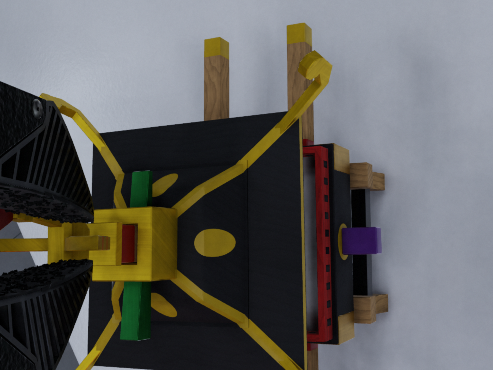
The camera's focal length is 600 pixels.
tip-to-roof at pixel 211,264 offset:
2.7 cm to the right, then 1.1 cm down, then 8.1 cm forward
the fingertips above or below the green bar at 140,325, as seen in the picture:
above
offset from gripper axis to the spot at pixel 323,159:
7.5 cm to the right, then 4.7 cm up
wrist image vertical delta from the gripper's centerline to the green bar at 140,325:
3.7 cm down
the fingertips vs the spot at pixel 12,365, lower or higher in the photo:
higher
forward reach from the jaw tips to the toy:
16.1 cm
